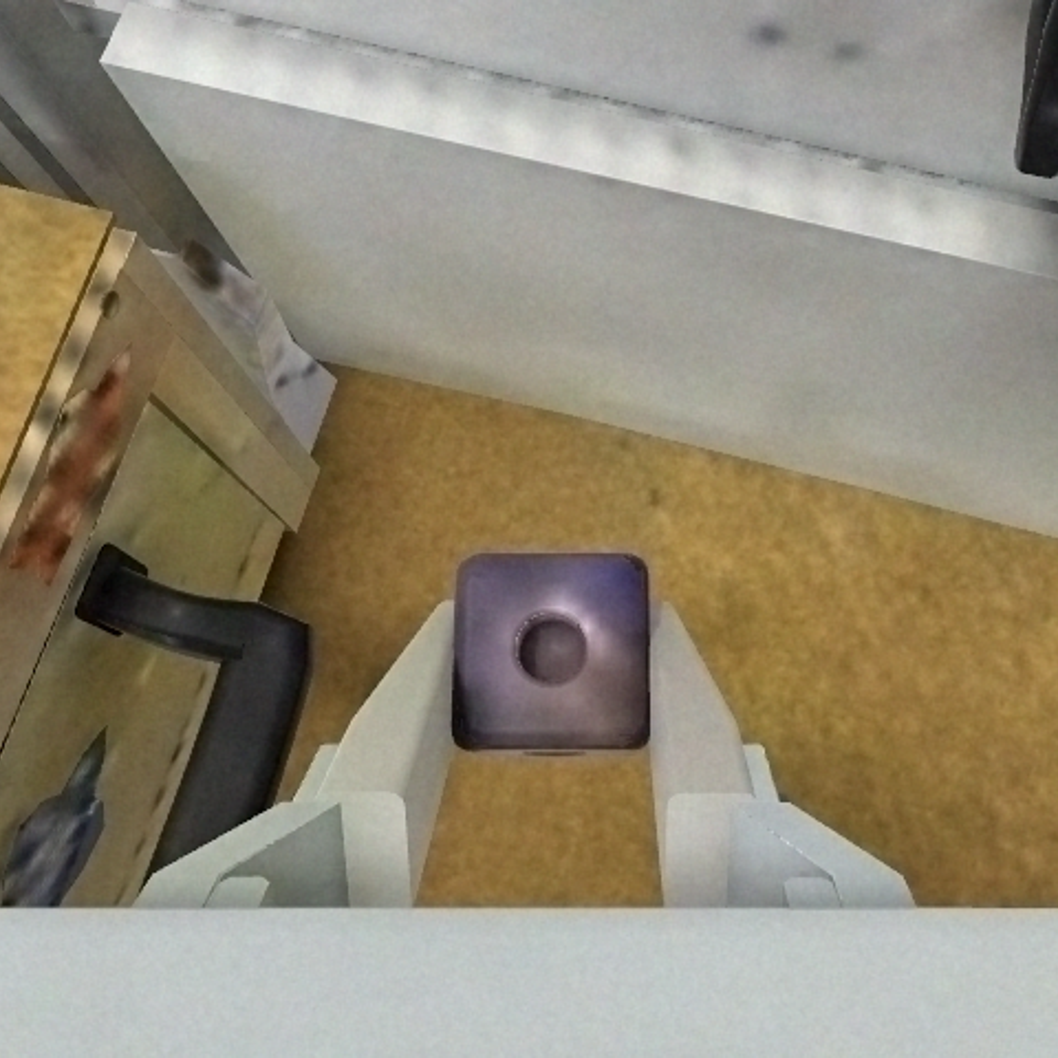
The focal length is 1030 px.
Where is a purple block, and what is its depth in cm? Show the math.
Position in the image: (514, 682)
Edges: (551, 553), (551, 756)
Span in the image = 756 - 553 = 203 px
Real span: about 3.5 cm
Distance from the camera = focal length * real span / span in the image = 1030 * 3.5 / 203 = 17.8 cm
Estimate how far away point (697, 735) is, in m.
0.146
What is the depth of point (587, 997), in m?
0.089
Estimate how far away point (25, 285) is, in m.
0.319
